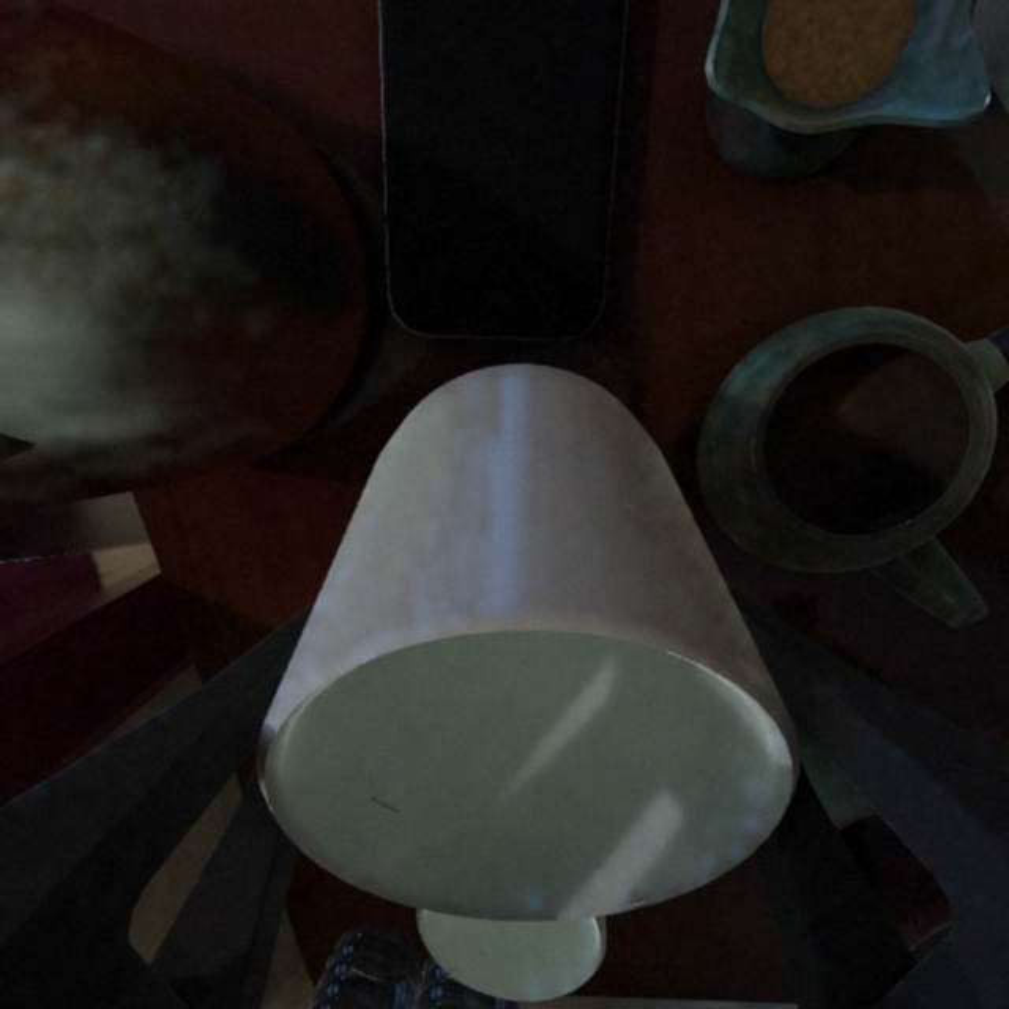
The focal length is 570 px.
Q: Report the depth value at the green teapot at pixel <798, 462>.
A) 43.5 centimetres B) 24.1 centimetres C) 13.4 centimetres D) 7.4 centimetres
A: B
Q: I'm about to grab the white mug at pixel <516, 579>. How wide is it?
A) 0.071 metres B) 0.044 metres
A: A
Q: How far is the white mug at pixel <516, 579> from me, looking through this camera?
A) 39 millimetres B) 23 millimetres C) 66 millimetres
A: C
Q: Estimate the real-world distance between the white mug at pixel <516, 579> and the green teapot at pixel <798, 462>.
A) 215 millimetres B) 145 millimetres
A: A
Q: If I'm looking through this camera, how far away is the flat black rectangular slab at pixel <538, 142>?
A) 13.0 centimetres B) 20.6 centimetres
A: B
